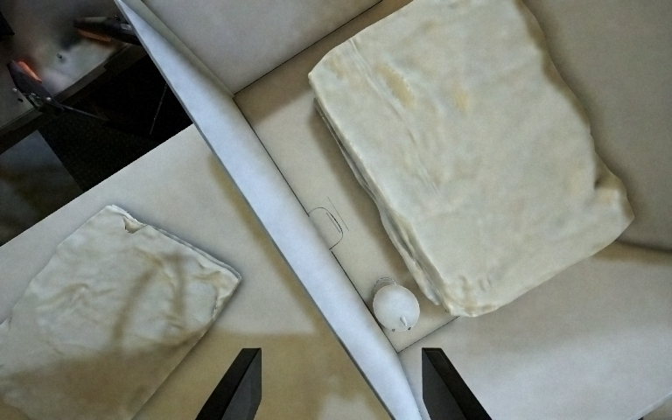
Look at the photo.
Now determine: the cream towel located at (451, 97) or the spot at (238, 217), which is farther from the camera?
The spot at (238, 217).
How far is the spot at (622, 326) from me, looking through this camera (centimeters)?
Approximately 18.3 cm.
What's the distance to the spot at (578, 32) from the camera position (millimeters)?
Approximately 185 mm.
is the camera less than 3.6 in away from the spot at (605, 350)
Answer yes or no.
no
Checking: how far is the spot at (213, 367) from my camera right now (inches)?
Estimated at 11.2 in.
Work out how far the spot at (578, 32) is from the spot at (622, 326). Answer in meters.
Somewhere around 0.256 m.
